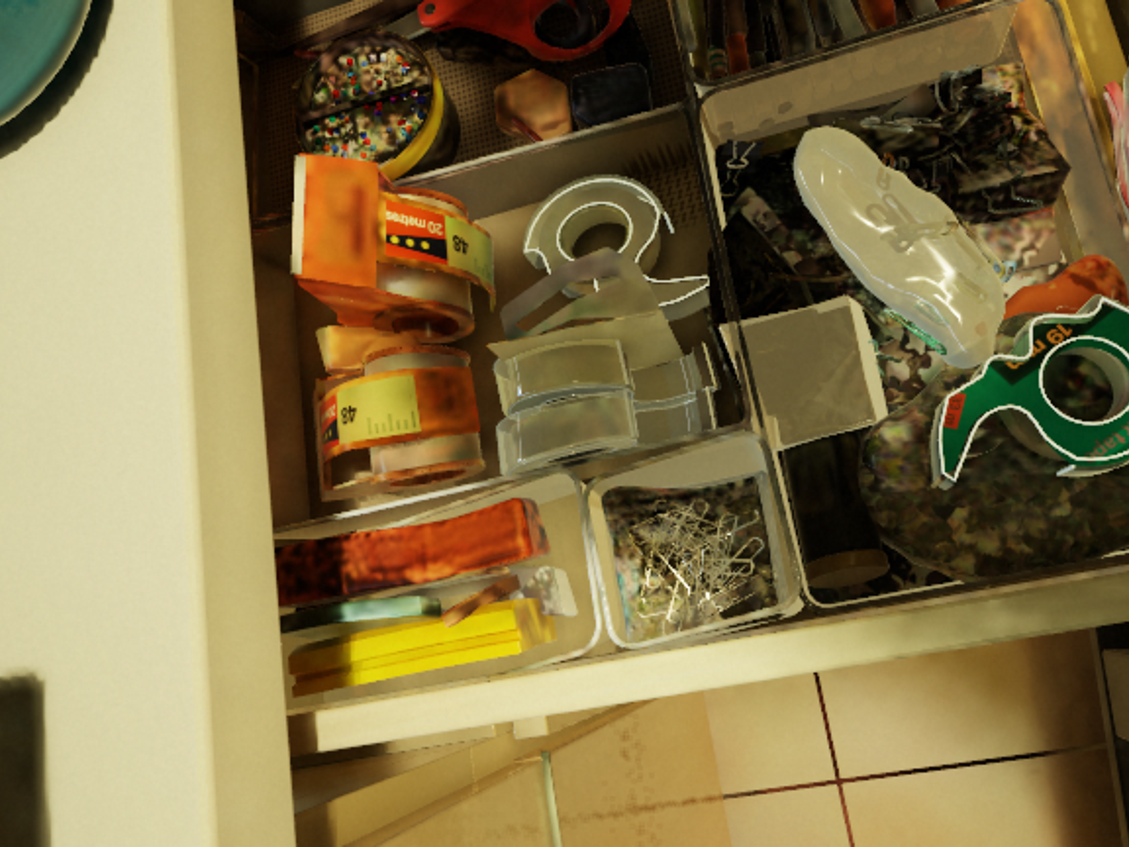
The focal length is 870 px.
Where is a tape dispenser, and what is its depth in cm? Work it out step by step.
Pixel: (1020, 398)
Edges: (1045, 316), (1060, 476)
Span in pixels = √((1060 − 1045)² + (476 − 316)²) = 161 px
Real span ≈ 5.8 cm
Distance = focal length × real span / span in pixels = 870 × 5.8 / 161 = 31.3 cm
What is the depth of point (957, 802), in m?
0.994
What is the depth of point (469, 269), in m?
0.393
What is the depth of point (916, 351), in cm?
38.3
